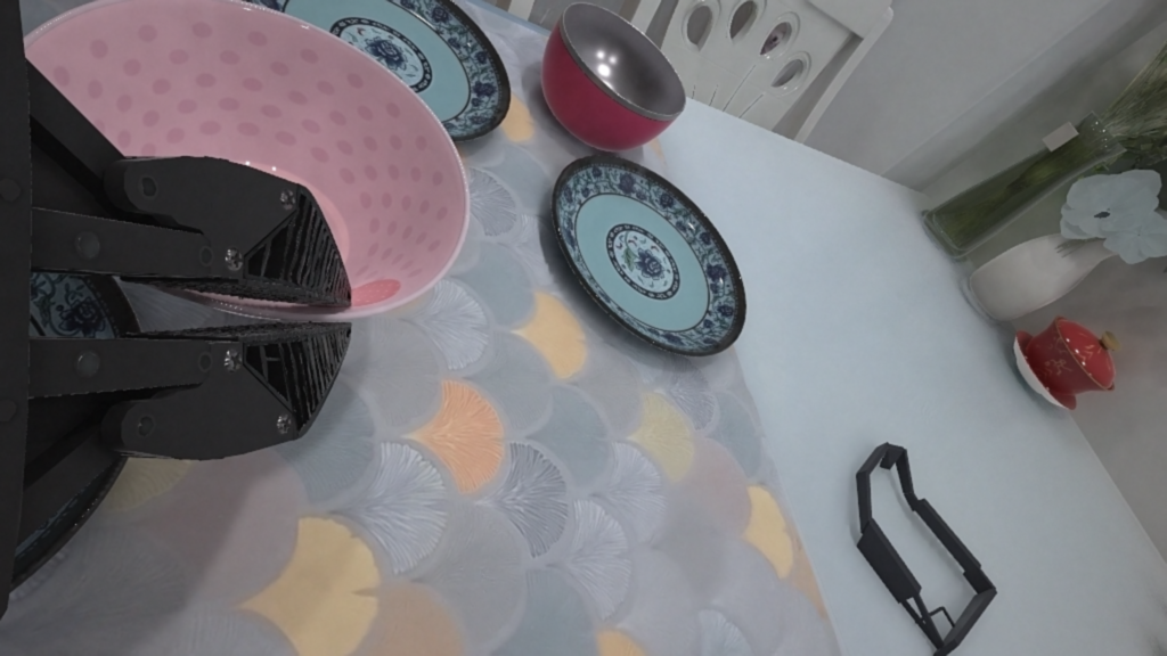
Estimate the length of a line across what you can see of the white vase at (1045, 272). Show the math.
Real size ~ 8.6 cm
Opposite edges: (1029, 240), (1058, 298)
Size in the image = sqrt((1058 - 1029)**2 + (298 - 240)**2) = 65 px
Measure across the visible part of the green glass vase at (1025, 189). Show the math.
Real size ~ 6.3 cm
Opposite edges: (1010, 165), (1035, 204)
Size in the image = sqrt((1035 - 1010)**2 + (204 - 165)**2) = 46 px
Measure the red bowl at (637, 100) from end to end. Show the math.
Real size ~ 11.4 cm
Opposite edges: (552, 29), (658, 134)
Size in the image = sqrt((658 - 552)**2 + (134 - 29)**2) = 149 px
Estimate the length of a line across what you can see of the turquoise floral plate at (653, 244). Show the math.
Real size ~ 17.9 cm
Opposite edges: (562, 170), (735, 342)
Size in the image = sqrt((735 - 562)**2 + (342 - 170)**2) = 244 px
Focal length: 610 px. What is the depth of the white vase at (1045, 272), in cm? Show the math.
Depth = focal length * real size / size in the image = 610 * 8.6 / 65 = 80.7 cm
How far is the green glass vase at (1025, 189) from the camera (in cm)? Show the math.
Depth = focal length * real size / size in the image = 610 * 6.3 / 46 = 83.5 cm
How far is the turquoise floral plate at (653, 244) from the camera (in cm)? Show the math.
Depth = focal length * real size / size in the image = 610 * 17.9 / 244 = 44.8 cm
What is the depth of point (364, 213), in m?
0.271
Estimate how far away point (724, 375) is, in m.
0.455
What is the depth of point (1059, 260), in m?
0.791
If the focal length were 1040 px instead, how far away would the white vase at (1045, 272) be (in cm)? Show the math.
Depth = focal length * real size / size in the image = 1040 * 8.6 / 65 = 137.6 cm
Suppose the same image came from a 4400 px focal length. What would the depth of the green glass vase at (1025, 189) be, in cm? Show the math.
Depth = focal length * real size / size in the image = 4400 * 6.3 / 46 = 602.6 cm
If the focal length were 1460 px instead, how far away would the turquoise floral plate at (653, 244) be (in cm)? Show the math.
Depth = focal length * real size / size in the image = 1460 * 17.9 / 244 = 107.1 cm
